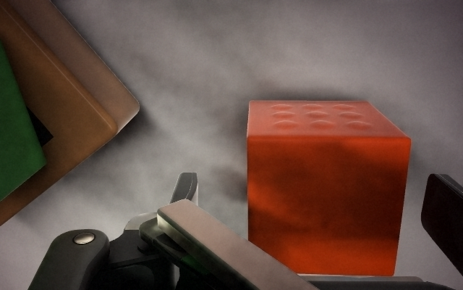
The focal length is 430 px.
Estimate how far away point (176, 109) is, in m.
0.196
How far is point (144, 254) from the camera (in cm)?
11.3
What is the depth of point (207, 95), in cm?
19.3
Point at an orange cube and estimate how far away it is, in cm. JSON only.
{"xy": [309, 169], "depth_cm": 14.3}
